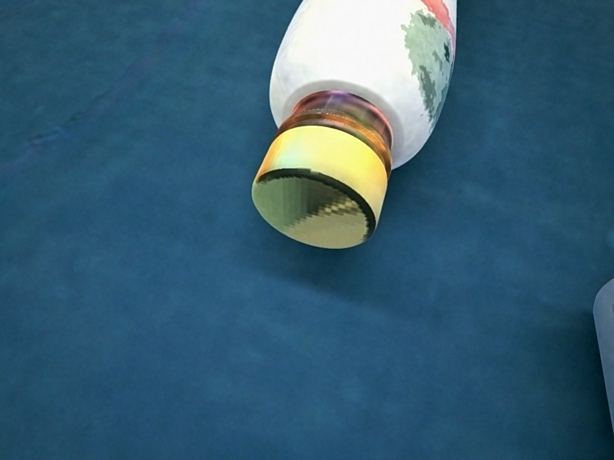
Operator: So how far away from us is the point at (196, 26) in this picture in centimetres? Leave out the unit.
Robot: 22.3
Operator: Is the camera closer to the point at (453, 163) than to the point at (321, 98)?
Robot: No
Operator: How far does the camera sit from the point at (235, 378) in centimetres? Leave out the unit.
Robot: 12.9
